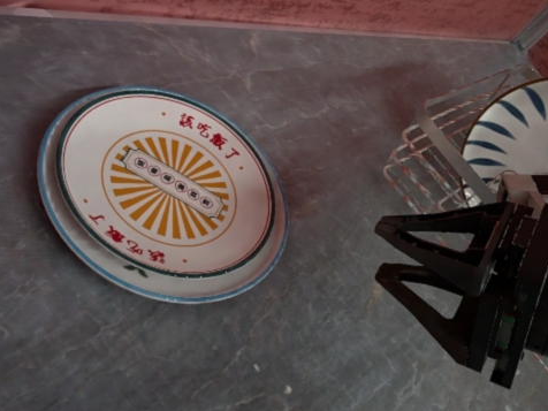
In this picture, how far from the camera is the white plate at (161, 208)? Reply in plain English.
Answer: About 0.422 m from the camera.
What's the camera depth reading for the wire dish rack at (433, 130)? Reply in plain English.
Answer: Maybe 0.503 m.
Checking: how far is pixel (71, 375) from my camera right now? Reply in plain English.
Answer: The camera is 0.341 m from pixel (71, 375).
